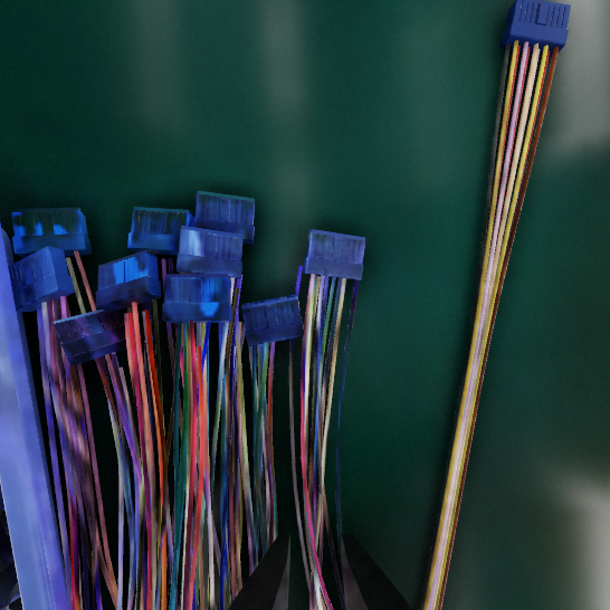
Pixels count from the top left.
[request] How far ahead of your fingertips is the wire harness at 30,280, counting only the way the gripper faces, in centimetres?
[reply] 1.0 cm
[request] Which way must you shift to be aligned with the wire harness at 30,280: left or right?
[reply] left
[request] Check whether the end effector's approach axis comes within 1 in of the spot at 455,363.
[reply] no
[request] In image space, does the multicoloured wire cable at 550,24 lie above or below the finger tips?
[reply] above
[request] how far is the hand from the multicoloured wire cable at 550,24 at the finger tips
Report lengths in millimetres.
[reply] 212 mm
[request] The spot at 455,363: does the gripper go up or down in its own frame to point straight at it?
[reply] up
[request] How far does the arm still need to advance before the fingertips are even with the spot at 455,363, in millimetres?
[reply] 18 mm
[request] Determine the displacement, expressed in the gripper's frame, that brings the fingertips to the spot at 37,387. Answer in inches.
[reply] 4.3 in to the left, 2.0 in up, 0.7 in forward
